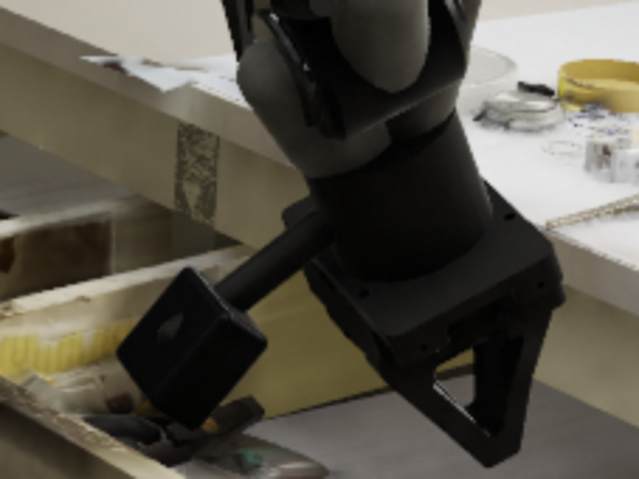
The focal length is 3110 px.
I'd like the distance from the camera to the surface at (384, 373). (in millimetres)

roughly 1063 mm

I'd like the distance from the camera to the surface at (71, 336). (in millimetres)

roughly 1494 mm

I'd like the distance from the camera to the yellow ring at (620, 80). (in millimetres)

roughly 1587 mm

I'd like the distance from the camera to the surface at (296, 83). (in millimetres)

roughly 980 mm

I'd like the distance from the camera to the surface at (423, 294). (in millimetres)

roughly 1042 mm

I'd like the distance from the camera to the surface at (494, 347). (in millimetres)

roughly 1119 mm

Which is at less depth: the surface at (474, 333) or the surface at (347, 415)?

the surface at (474, 333)

